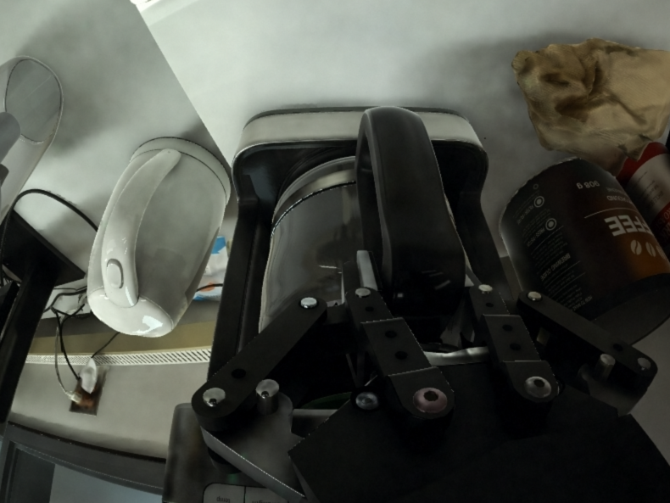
**What is the true 3D distance from the point at <602, 192> to the white electric kettle at <127, 258> in centimetres?**
44.4

**Compare the depth of the coffee tub at <549, 221> and the crumpled brown paper bag at <579, 105>. Which is farther?**
coffee tub

**Depth estimate for the white electric kettle at <127, 258>, please. In centimetres, please.**
28.9

